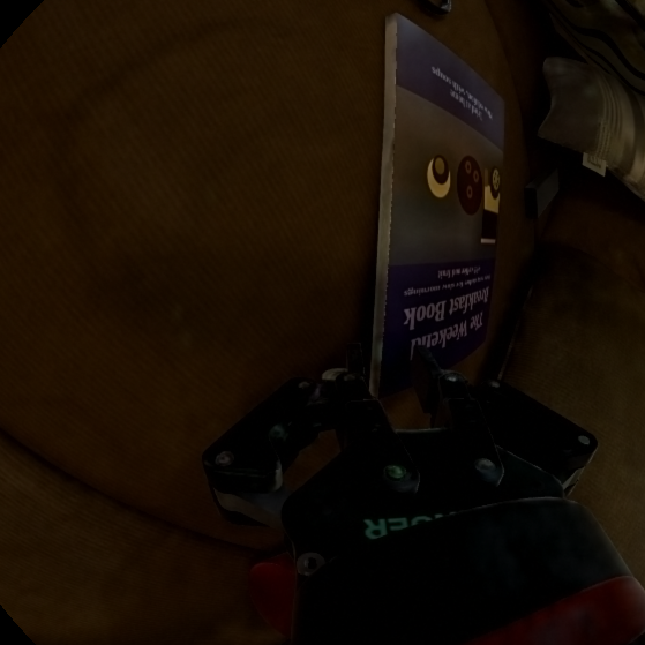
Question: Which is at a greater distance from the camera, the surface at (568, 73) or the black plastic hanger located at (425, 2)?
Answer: The surface at (568, 73) is further.

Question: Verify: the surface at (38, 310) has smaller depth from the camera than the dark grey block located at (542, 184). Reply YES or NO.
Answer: YES

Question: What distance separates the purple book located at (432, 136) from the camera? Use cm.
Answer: Approximately 14.5 centimeters.

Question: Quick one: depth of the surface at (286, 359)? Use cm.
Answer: I'd say 15.0 centimeters.

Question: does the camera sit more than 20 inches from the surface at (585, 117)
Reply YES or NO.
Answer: NO

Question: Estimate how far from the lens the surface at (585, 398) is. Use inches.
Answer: Its depth is about 7.5 inches.

